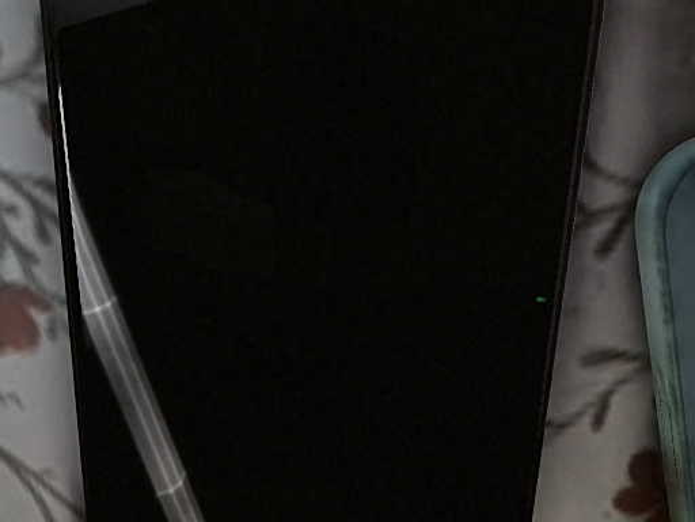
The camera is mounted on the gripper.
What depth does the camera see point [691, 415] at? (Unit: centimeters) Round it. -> 9 cm
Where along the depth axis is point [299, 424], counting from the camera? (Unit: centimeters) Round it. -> 9 cm
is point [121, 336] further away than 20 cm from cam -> no
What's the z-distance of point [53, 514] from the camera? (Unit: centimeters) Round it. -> 10 cm
